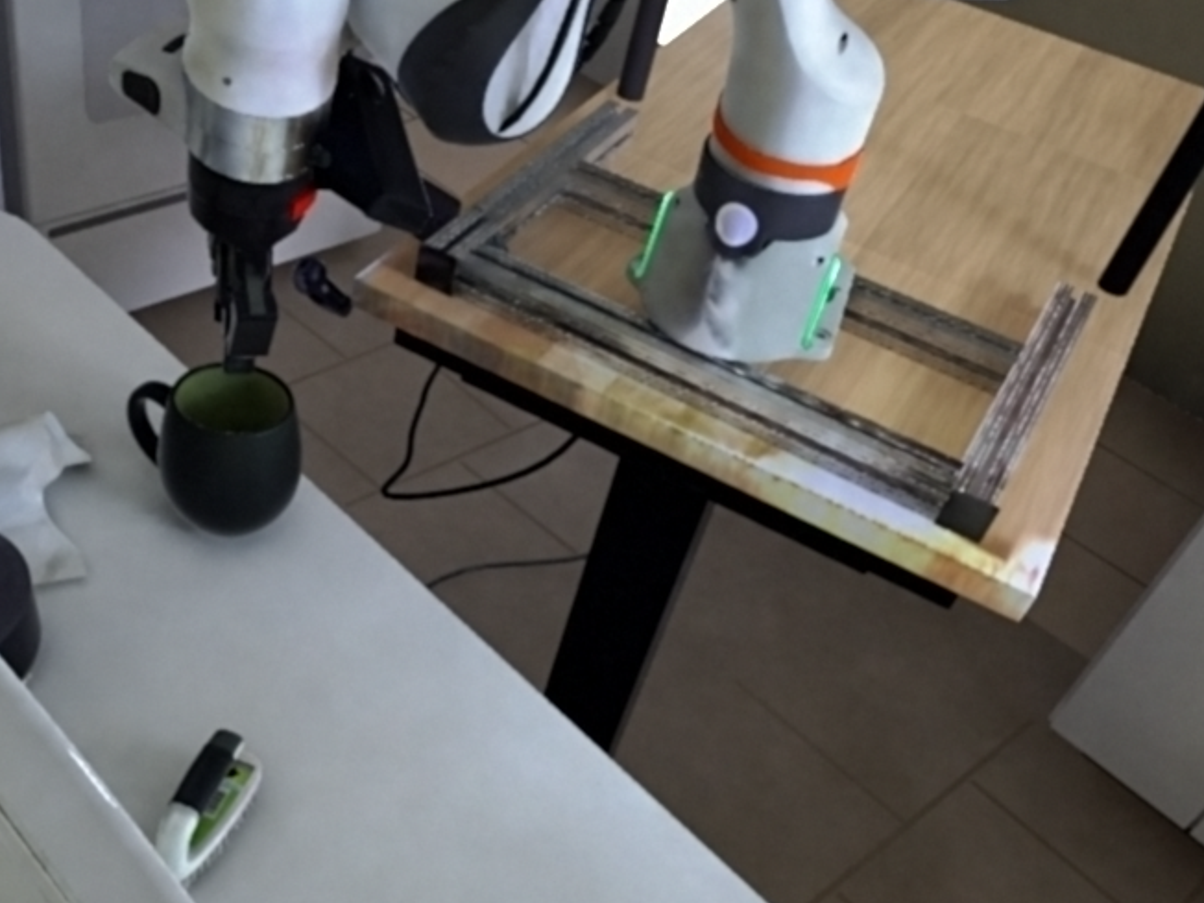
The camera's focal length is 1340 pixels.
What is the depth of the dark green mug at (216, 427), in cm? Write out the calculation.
Actual span ≈ 12.6 cm
Opposite edges: (198, 365), (247, 535)
Span in the image = √((247 − 198)² + (535 − 365)²) = 177 px
Distance = focal length × actual span ÷ span in the image = 1340 × 12.6 ÷ 177 = 95.4 cm
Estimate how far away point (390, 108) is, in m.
0.846
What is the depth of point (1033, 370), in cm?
116.7
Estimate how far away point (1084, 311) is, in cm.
122.7
